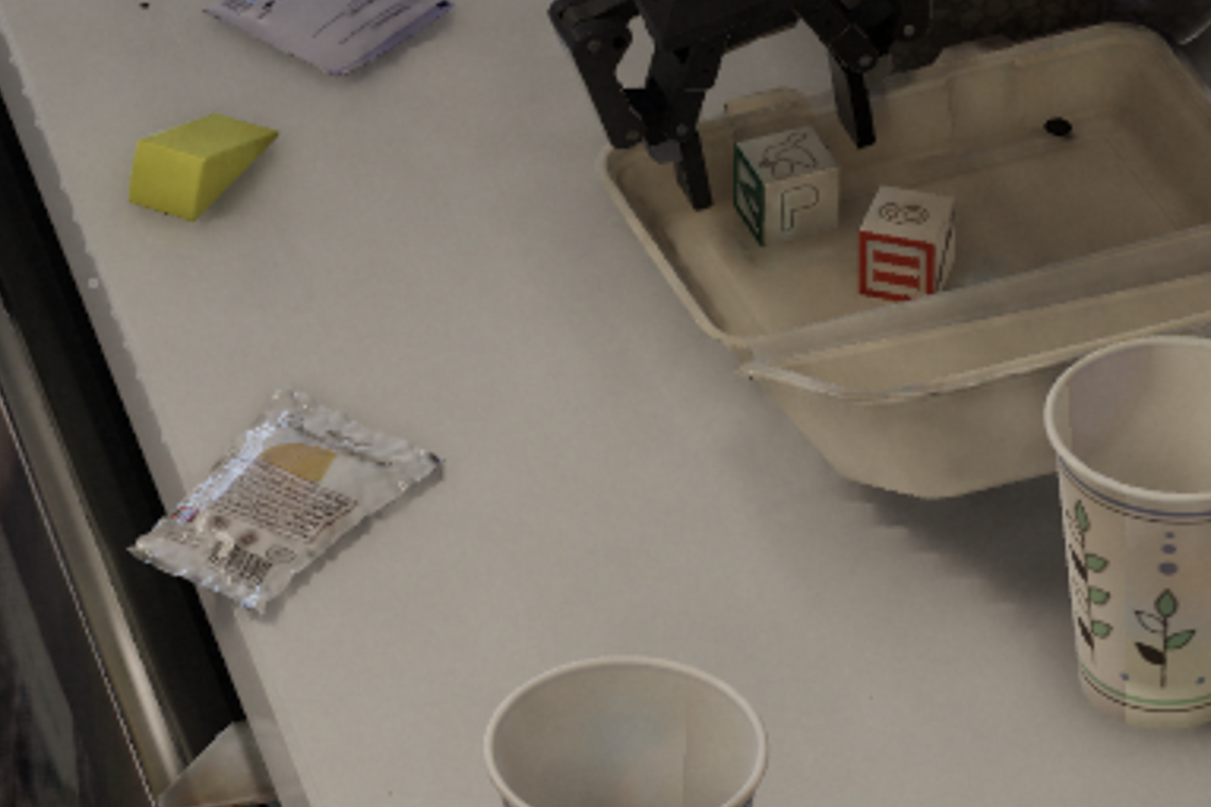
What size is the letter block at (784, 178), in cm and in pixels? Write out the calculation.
Real size ≈ 4.1 cm
Endpoints: (773, 133), (799, 238)
Size in pixels = √((799 - 773)² + (238 - 133)²) = 108 px
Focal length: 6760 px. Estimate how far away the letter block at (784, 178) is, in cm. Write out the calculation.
Distance = focal length · real size / size in pixels = 6760 · 4.1 / 108 = 256.6 cm
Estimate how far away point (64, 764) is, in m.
2.630
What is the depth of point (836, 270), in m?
2.525
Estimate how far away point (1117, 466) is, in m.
2.317
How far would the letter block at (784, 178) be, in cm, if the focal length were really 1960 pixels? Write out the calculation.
Distance = focal length · real size / size in pixels = 1960 · 4.1 / 108 = 74.4 cm
